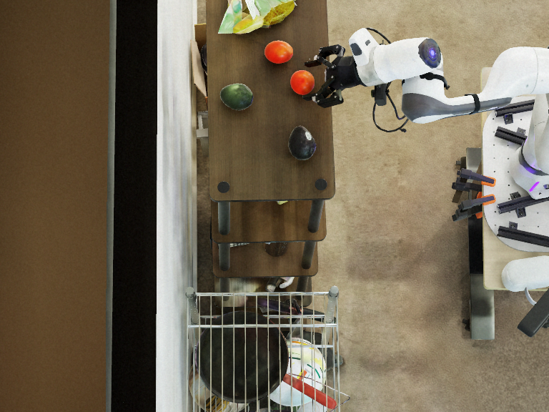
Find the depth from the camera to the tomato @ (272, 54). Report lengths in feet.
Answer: approximately 11.3 feet
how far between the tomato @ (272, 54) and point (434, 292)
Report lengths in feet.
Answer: approximately 5.2 feet
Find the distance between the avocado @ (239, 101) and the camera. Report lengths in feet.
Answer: approximately 11.2 feet
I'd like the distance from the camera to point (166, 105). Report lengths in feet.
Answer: approximately 12.1 feet
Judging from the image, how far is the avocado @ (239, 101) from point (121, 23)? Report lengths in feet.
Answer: approximately 3.3 feet
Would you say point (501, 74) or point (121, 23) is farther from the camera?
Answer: point (501, 74)
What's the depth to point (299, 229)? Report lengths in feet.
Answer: approximately 12.3 feet
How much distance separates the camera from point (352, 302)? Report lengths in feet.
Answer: approximately 15.7 feet
